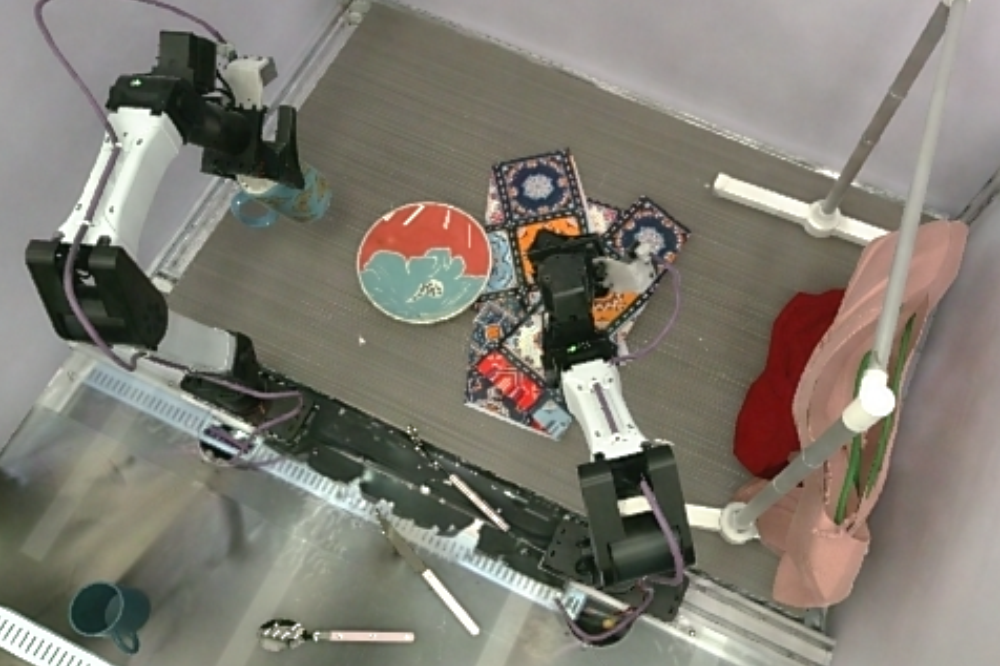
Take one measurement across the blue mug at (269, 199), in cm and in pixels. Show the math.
True size ≈ 14.6 cm
Opposite edges: (231, 210), (329, 183)
Size in pixels = √((329 - 231)² + (210 - 183)²) = 102 px
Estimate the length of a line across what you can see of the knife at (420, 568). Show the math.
True size ≈ 22.2 cm
Opposite edges: (376, 516), (475, 634)
Size in pixels = √((475 - 376)² + (634 - 516)²) = 154 px
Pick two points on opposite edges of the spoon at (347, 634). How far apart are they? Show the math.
True size ≈ 21.4 cm
Opposite edges: (256, 634), (413, 634)
Size in pixels = 413 - 256 = 157 px
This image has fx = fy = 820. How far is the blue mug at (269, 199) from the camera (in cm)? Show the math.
Depth = focal length × true size / size in pixels = 820 × 14.6 / 102 = 117.4 cm
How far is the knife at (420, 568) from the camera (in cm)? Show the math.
Depth = focal length × true size / size in pixels = 820 × 22.2 / 154 = 118.2 cm
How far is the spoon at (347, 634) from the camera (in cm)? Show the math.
Depth = focal length × true size / size in pixels = 820 × 21.4 / 157 = 111.8 cm
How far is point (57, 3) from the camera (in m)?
1.040
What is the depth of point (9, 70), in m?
1.016
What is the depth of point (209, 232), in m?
1.378
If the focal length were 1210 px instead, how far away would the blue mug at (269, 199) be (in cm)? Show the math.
Depth = focal length × true size / size in pixels = 1210 × 14.6 / 102 = 173.2 cm
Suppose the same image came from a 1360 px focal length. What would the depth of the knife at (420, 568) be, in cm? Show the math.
Depth = focal length × true size / size in pixels = 1360 × 22.2 / 154 = 196.1 cm
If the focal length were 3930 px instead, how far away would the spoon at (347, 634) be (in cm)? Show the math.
Depth = focal length × true size / size in pixels = 3930 × 21.4 / 157 = 535.7 cm
